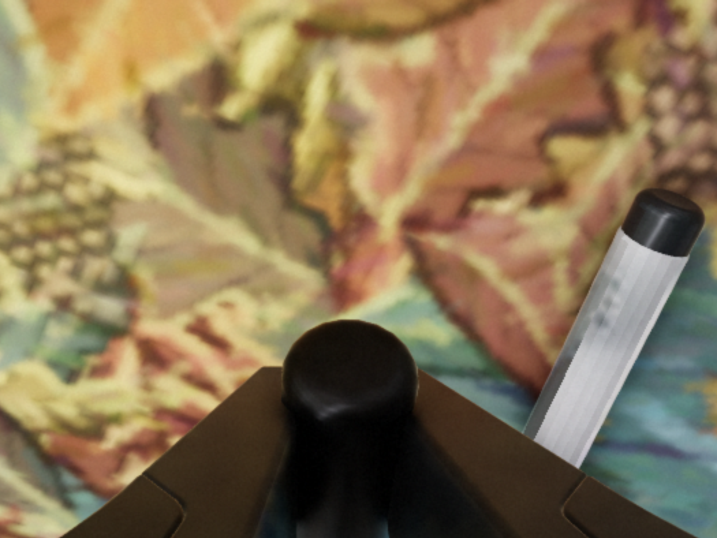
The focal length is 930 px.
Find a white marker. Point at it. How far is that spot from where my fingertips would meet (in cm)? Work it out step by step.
Where the fingertips would meet: at (330, 410), depth ≈ 11.0 cm
White marker: at (648, 230), depth ≈ 17.9 cm
Forward = object depth − fingertip depth = 17.9 − 11.0 = 6.9 cm
Right of the fingertips ≈ 6.3 cm
Down from the fingertips ≈ -2.4 cm
Straight-line distance = √(forward² + right² + down²) = √(6.9² + 6.3² + (-2.4)²) = 9.6 cm
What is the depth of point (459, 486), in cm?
7.5
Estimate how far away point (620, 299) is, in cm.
18.5
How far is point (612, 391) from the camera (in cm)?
19.4
